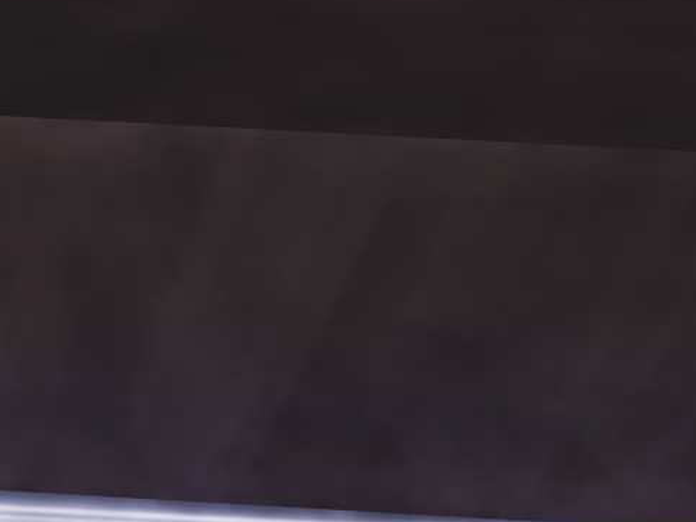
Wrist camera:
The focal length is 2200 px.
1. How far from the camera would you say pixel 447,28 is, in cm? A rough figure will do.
The depth is 10 cm.
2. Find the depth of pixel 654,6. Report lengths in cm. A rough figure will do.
I'd estimate 10 cm.
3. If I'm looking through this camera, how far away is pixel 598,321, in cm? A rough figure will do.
The camera is 10 cm from pixel 598,321.
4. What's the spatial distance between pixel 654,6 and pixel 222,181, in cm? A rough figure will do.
About 2 cm, straight-line.
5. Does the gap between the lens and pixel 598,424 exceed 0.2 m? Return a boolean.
False
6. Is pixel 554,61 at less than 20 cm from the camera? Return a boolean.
True
